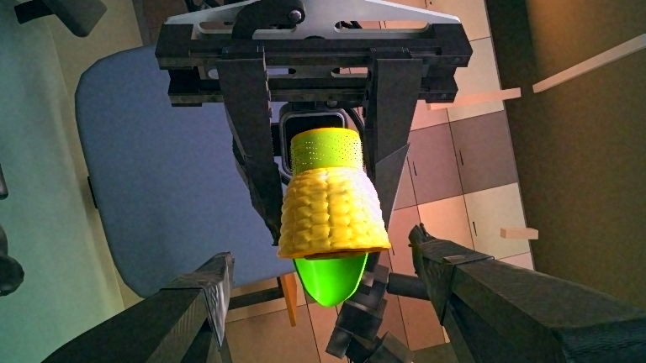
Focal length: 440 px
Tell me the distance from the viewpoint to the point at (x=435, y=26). Approx. 22.1 cm.
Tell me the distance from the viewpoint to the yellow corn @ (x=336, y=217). Approx. 13.4 cm.
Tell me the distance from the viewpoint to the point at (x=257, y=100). Approx. 17.9 cm.
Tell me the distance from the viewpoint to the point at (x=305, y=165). Approx. 14.6 cm.
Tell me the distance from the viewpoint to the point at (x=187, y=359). Approx. 11.6 cm.
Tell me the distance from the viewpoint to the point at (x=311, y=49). Approx. 20.8 cm.
